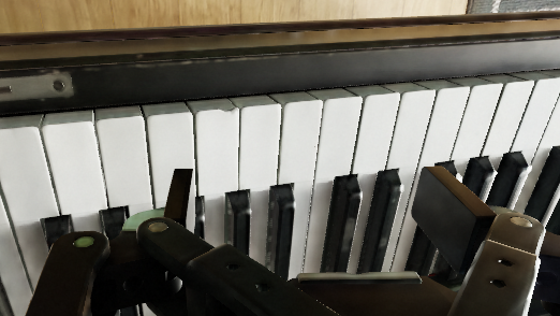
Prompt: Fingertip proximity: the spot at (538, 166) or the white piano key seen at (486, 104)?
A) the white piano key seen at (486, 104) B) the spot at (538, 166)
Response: A

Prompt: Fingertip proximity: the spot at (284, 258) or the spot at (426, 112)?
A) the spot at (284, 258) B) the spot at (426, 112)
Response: A

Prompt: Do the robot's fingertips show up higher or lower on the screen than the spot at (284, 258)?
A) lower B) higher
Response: B

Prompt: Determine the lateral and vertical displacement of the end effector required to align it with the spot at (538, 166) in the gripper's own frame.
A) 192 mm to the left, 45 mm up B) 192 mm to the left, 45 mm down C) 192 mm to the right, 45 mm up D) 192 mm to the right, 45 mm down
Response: D

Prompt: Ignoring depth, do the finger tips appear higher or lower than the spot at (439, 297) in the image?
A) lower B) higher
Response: B

